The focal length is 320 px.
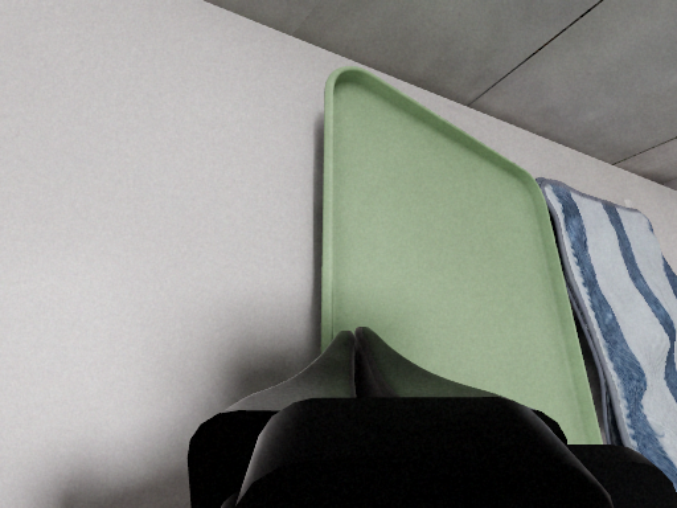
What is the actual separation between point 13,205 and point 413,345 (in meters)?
0.193

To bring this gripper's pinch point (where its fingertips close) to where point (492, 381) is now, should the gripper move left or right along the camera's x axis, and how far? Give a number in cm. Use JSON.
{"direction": "right", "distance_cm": 9.9}

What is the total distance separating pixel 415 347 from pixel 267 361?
0.084 metres

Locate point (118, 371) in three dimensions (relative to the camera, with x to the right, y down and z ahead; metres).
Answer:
(-0.087, 0.046, 0.127)

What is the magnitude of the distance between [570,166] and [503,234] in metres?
0.267

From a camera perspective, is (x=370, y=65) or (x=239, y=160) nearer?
(x=239, y=160)

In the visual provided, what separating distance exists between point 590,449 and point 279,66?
24.5 centimetres

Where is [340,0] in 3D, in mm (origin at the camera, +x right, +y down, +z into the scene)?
(1, -177, 223)

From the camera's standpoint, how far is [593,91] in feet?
1.197

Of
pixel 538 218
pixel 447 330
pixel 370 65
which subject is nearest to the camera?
pixel 447 330

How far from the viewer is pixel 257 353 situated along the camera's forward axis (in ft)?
0.511

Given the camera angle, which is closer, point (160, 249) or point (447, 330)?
point (160, 249)

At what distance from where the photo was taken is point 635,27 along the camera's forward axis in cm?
28.5

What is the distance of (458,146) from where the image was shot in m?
0.272

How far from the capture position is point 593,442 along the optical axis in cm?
25.7

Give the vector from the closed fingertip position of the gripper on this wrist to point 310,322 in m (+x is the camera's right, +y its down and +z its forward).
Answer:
(-0.021, 0.002, 0.061)

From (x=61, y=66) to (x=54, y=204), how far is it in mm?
69

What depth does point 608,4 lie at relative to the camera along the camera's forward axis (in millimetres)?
260

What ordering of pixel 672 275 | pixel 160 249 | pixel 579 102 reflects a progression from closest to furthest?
pixel 160 249
pixel 579 102
pixel 672 275

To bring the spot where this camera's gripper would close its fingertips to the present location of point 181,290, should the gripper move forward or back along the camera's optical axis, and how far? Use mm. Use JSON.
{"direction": "forward", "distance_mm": 32}

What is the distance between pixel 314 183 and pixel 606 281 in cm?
37.1

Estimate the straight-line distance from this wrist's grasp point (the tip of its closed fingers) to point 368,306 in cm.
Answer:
5.9

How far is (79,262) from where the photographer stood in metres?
0.130

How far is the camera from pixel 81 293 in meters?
0.128

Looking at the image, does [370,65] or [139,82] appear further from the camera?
[370,65]

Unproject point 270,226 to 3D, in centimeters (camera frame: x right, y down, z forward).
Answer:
(-3.8, -1.5, 17.9)

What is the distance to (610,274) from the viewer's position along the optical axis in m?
0.381
